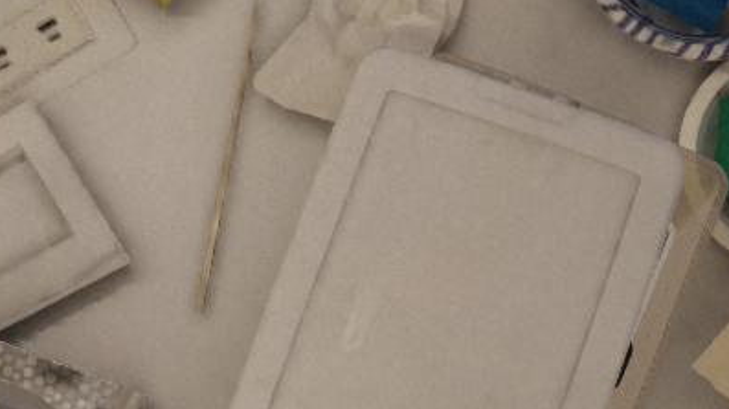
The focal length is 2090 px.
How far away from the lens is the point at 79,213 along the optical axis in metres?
1.325

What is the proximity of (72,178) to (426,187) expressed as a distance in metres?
0.247

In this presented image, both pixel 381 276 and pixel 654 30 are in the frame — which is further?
pixel 654 30

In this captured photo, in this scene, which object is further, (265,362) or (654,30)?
(654,30)

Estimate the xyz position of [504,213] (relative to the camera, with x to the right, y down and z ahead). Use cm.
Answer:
(8.1, 0.5, 121.8)

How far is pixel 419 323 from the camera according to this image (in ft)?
3.978

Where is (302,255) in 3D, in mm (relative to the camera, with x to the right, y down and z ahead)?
(-37, 30, 1221)

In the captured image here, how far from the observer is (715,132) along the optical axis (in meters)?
1.344

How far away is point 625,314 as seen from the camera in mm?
1201

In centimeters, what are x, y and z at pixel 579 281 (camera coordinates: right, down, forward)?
(12.3, 4.4, 120.9)

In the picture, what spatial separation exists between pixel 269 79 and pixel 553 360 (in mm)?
273

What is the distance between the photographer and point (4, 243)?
133.9cm

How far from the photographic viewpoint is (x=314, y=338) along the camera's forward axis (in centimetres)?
121.6

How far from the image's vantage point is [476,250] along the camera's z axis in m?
1.216

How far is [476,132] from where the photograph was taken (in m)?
1.226

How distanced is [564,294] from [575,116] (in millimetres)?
104

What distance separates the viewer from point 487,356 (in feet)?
3.958

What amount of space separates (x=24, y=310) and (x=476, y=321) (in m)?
0.301

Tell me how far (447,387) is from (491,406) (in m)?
0.027

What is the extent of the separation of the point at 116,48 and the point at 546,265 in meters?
0.339
